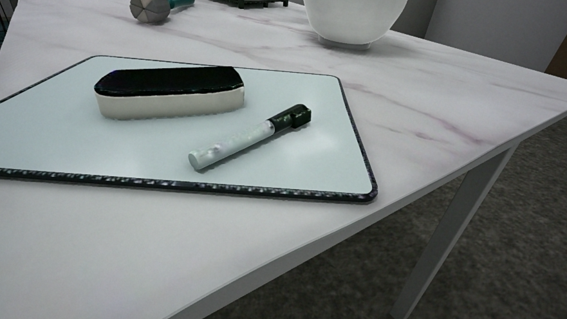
For this image, determine the depth of the white marker @ [204, 159].
I'd say 7.2 inches.
Would you say the spot at pixel [114, 181] is behind the teal handled utensil @ [141, 10], depth-wise, from the camera's view? Answer yes or no.
no
The spot at pixel [78, 103] vs the spot at pixel [15, 300]: is the first one farther from the camera? Answer yes or no.
yes
Would the spot at pixel [19, 287] be more than 8 inches from the camera in this shot? Answer yes or no.
no
Estimate the distance from the camera to the spot at pixel [324, 51].
18.8 inches, roughly.
